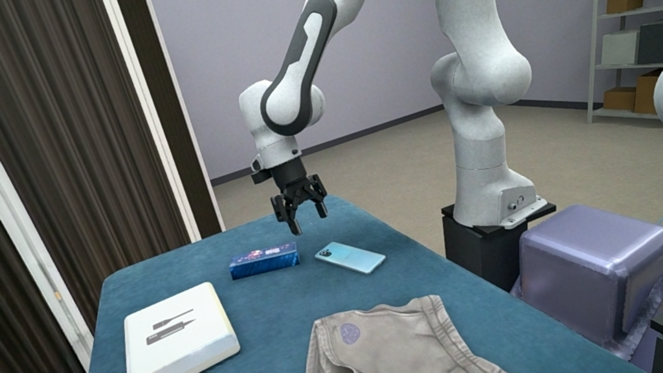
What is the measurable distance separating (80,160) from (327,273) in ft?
3.20

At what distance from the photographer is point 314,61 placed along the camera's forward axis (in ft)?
2.27

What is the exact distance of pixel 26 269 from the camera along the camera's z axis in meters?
1.12

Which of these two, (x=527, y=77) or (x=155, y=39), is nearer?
(x=527, y=77)

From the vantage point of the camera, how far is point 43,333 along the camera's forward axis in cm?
115.3

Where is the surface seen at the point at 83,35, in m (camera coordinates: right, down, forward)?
(-0.840, -0.509, 1.297)

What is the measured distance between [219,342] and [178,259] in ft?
1.53

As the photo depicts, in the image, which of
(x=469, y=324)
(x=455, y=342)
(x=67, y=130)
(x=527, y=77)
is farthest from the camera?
(x=67, y=130)

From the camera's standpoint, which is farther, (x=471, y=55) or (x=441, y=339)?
(x=471, y=55)

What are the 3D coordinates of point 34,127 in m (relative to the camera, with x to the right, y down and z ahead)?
(-0.894, -0.178, 1.155)

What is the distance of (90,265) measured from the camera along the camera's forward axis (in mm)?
1299

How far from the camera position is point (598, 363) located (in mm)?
525

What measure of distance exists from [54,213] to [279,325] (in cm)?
92.1

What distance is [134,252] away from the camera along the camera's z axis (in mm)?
1455

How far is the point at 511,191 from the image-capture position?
874mm

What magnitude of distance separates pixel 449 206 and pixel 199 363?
2.257 ft

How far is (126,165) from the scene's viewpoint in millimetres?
1433

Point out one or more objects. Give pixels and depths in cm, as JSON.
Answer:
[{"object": "light blue smartphone", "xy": [360, 256], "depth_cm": 87.2}, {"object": "long blue box", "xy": [280, 256], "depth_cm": 89.3}, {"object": "white box", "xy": [193, 317], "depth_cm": 71.5}]
